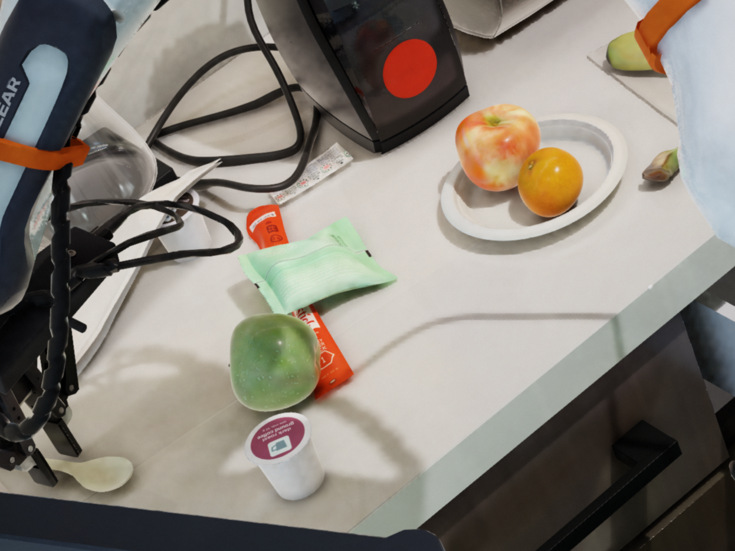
What distance is the coffee pod located at 282,435 from the camera at? (Unit: m) Just the number.

1.5

Give me the range from the camera to the orange located at 548,177. (Unit: m) Just the number.

1.6

depth of the pale spoon located at 107,469
(Unit: m) Just the number.

1.6

camera distance: the spot at pixel 45,15 less than the green apple located at 274,352?

Yes.

Please tell me the depth of the spot at pixel 489,53 as seen from the camera. (Unit: m) Just the number.

1.8

Which is at a greater distance from the camera, the spot at pixel 153,90 or the green packet located at 295,277?

spot at pixel 153,90

